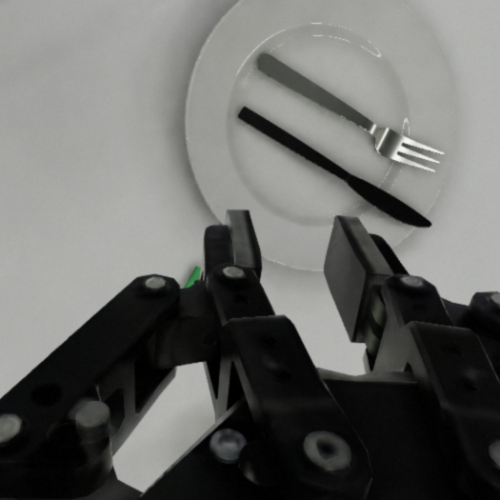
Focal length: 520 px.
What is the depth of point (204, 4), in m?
0.45
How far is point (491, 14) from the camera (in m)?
0.51
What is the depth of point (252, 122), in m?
0.45
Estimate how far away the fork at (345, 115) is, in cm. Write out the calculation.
True size: about 17.4 cm
Edges: (256, 65), (421, 158)
Size in pixels = sqrt((421 - 256)^2 + (158 - 65)^2) = 189 px
Distance = focal length * true size / size in pixels = 520 * 17.4 / 189 = 47.9 cm
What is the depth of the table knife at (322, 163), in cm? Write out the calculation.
True size: about 20.1 cm
Edges: (239, 113), (426, 227)
Size in pixels = sqrt((426 - 239)^2 + (227 - 113)^2) = 219 px
Distance = focal length * true size / size in pixels = 520 * 20.1 / 219 = 47.7 cm
